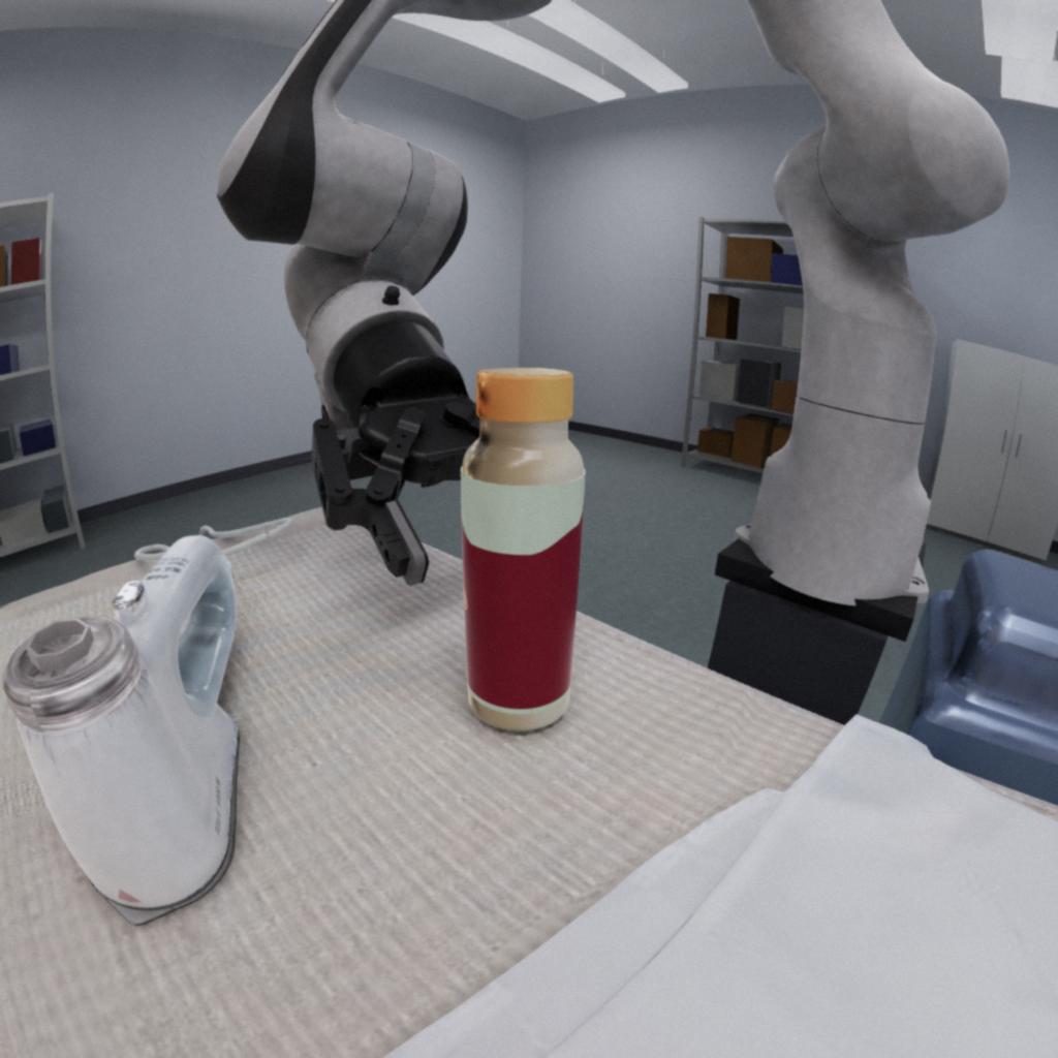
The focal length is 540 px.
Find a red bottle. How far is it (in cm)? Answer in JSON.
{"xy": [535, 489], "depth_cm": 20.9}
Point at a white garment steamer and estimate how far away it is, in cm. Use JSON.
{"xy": [141, 730], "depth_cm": 13.7}
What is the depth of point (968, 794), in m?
0.186
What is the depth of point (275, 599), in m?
0.367
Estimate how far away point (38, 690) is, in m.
0.109
